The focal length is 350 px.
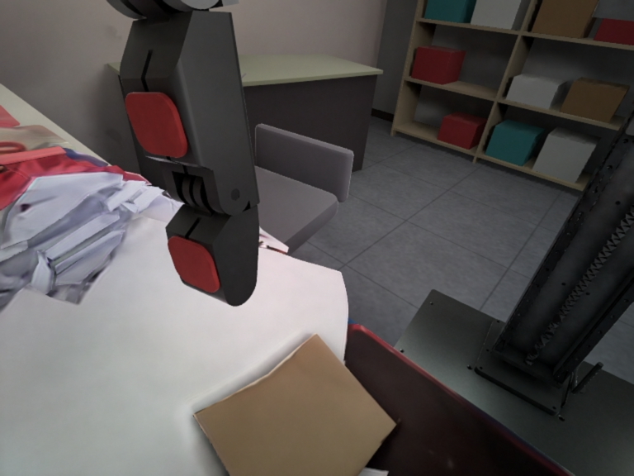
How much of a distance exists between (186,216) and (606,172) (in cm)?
61.1

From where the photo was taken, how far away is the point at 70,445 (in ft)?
0.85

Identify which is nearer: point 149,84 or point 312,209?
point 149,84

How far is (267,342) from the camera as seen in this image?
36.8 cm

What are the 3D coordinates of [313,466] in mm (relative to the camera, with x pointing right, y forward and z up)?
(-3, 281, -184)

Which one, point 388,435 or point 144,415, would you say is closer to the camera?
point 144,415

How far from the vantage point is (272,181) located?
4.576ft

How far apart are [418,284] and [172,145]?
159.7cm

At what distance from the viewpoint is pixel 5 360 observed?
0.29m

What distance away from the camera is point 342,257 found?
175.2 centimetres

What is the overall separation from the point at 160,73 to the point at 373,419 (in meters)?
0.32

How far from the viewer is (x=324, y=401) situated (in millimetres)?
328

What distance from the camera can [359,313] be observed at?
4.770 feet

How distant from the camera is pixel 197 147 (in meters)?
0.15

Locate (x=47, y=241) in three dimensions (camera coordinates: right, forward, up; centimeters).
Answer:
(-30.7, 39.7, -0.4)

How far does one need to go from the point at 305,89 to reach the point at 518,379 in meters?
1.72

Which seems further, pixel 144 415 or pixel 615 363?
pixel 615 363
